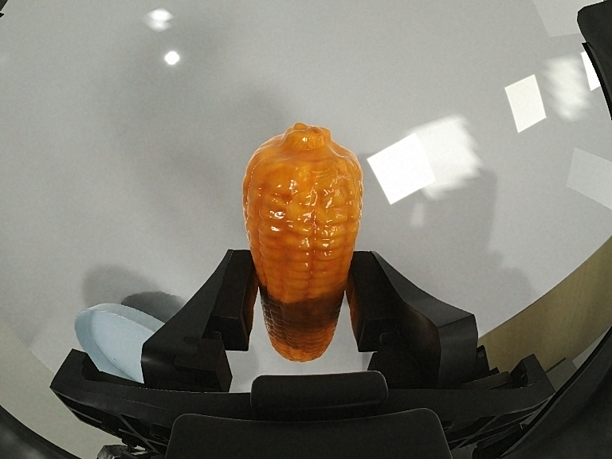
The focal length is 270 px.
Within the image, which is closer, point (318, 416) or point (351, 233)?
point (318, 416)

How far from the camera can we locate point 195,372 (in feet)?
0.200

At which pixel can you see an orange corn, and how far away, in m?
[297,288], 0.091 m

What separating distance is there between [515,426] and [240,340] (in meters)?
0.435

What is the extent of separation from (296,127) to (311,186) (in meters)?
0.024

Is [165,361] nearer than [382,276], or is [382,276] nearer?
[165,361]

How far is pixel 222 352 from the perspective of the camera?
0.069 m

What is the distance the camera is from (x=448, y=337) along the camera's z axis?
0.056 meters

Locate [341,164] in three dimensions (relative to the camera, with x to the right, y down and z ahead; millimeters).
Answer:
(11, -19, 77)

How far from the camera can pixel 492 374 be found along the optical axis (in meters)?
0.313

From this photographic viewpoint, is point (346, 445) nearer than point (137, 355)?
Yes

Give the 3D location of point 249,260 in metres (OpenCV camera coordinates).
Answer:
(-0.024, 0.013, 0.111)

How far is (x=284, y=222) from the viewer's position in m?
0.078

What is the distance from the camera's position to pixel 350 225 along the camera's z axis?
0.083 metres

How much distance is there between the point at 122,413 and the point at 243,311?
0.054 m

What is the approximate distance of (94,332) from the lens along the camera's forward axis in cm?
22.3

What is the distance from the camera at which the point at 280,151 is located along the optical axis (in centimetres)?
8.1

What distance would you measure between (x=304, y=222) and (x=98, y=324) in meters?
0.286
